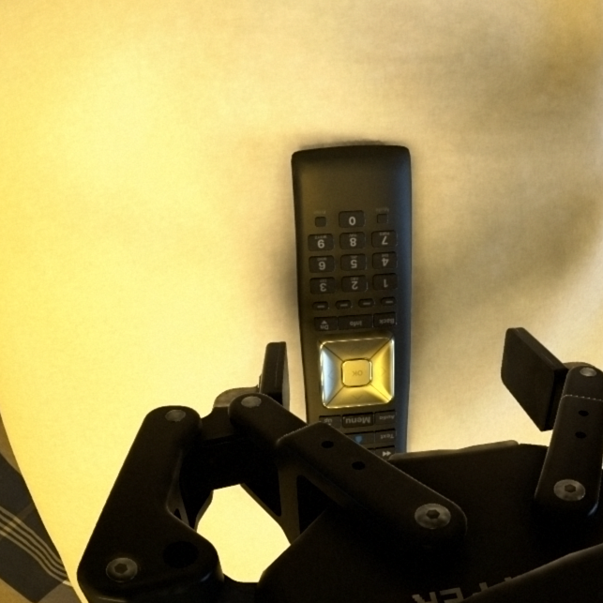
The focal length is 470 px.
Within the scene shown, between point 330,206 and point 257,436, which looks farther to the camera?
point 330,206

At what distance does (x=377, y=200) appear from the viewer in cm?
18.7

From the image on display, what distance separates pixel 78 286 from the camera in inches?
8.55

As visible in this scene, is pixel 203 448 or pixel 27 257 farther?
pixel 27 257

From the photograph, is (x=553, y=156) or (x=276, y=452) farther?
(x=553, y=156)

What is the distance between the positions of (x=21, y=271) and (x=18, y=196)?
0.131 feet

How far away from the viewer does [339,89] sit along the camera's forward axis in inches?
7.46

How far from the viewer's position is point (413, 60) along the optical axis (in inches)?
7.37

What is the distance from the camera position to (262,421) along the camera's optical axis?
0.349 ft

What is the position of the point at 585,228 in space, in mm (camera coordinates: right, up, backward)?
(144, 34, -207)

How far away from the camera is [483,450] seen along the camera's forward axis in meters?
0.094

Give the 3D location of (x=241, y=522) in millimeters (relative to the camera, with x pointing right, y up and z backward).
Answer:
(-34, -125, -245)

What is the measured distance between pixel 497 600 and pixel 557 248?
8.32 inches

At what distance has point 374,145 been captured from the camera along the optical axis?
0.606ft

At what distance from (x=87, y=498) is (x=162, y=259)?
17.0 centimetres

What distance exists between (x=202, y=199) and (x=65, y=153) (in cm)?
7.5

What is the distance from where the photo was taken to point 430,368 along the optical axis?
0.221m
